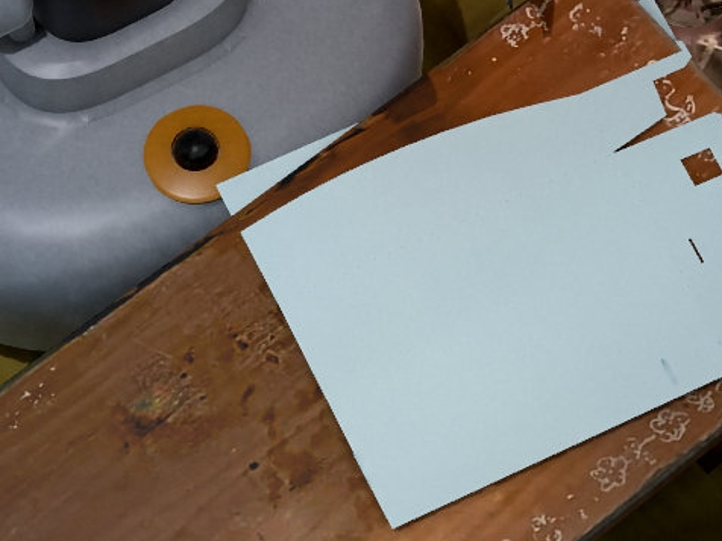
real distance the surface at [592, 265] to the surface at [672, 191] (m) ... 0.10
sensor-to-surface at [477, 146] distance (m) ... 3.28
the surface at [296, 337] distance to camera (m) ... 3.21
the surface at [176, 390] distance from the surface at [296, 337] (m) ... 0.11
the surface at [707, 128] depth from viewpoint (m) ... 3.29
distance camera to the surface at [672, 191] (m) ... 3.26
